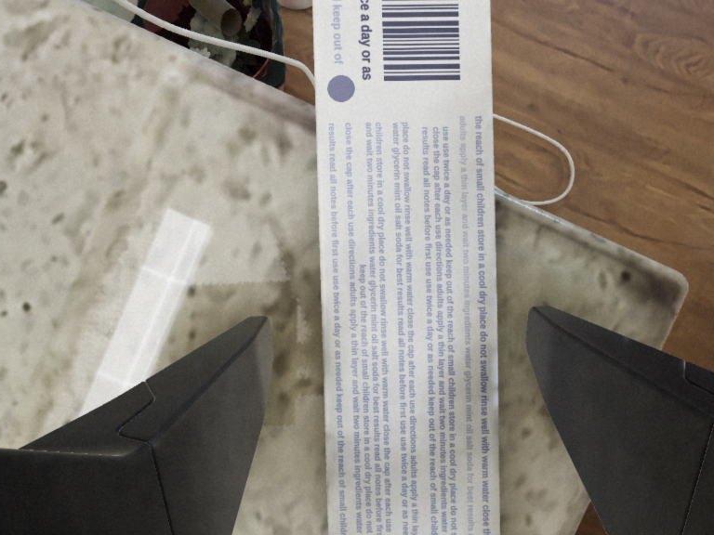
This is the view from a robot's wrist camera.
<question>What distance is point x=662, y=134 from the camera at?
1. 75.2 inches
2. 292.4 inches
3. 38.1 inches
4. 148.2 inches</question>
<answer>3.</answer>
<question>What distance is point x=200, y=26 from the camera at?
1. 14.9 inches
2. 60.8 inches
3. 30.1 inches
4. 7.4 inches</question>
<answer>3.</answer>
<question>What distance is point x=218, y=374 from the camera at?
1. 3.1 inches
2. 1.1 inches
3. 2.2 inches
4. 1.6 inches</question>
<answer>1.</answer>
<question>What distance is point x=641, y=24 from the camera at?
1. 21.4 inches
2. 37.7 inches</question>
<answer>2.</answer>
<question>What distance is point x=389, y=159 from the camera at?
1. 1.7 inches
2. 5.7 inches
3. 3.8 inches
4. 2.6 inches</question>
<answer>3.</answer>
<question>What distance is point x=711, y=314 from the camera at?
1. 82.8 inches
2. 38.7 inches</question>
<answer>2.</answer>
